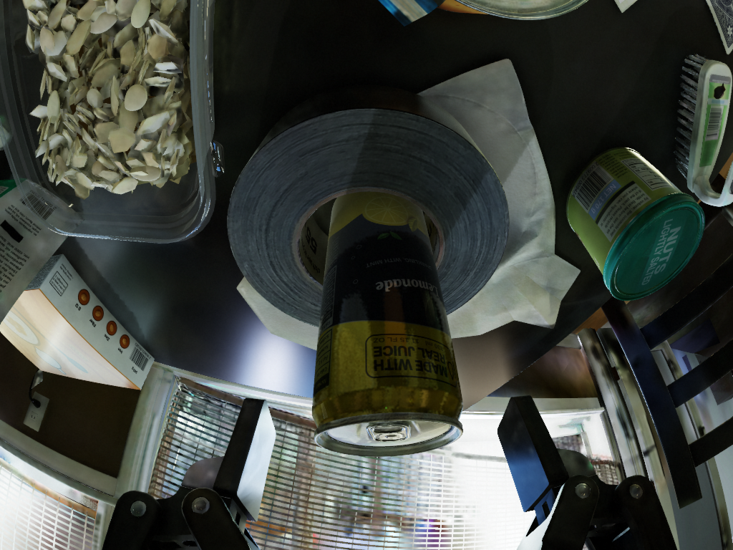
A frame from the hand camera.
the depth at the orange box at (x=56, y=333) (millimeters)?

244

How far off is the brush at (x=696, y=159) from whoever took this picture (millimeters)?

131

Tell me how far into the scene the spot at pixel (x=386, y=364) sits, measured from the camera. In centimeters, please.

9.8

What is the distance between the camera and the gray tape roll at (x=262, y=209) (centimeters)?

15.0

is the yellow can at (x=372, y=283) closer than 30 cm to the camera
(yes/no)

yes

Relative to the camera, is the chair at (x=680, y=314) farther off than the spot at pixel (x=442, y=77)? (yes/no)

yes

